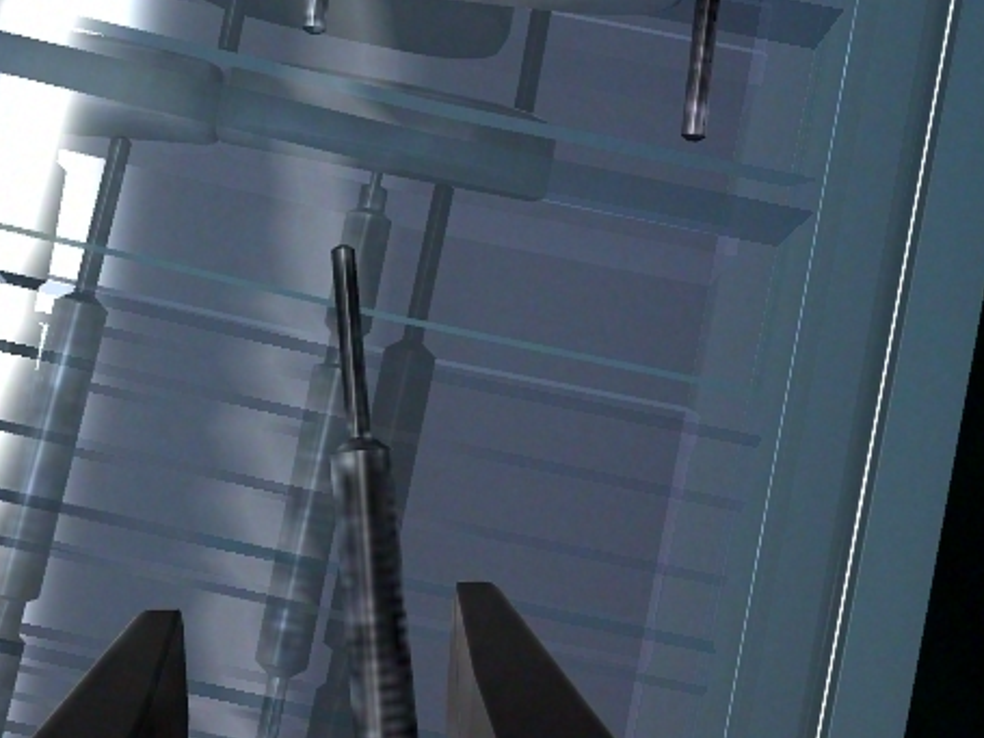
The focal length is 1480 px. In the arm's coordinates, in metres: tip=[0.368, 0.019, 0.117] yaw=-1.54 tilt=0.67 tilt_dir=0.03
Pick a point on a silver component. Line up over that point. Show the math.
Silver component: at (388, 639)
Where the gripper would land: (322, 634)
Offset right in the image ~ 0.006 m
Offset up in the image ~ 0.000 m
Image right, in the arm's axes = (cos(yaw), sin(yaw)) = (cos(-1.54), sin(-1.54)) = (0.031, -1.000)
Image up, in the arm's axes = (-sin(yaw), cos(yaw)) = (1.000, 0.031)
Move = offset right * image right + offset up * image up = 0.006 * (0.031, -1.000) + 0.000 * (1.000, 0.031) = (0.000, -0.006) m
New position = tip + move = (0.368, 0.019) + (0.000, -0.006) = (0.368, 0.013) m
Length of the move = sqrt(0.000**2 + (-0.006)**2) = 0.006 m
Lined up already (within 0.02 m)? 0.006 < 0.02, so yes
